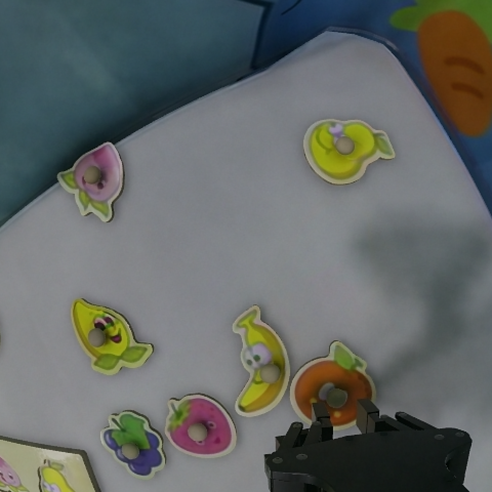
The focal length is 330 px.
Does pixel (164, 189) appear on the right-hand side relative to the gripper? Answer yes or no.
No
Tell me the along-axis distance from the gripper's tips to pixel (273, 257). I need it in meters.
About 0.028m
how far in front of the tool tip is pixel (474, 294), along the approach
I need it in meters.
About 0.028m
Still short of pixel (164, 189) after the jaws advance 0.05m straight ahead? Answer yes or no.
No
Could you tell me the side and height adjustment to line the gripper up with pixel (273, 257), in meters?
Left 0.039m; up 0.095m
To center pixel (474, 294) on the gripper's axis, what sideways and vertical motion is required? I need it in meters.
Right 0.108m; up 0.067m
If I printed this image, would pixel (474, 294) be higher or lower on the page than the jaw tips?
Higher
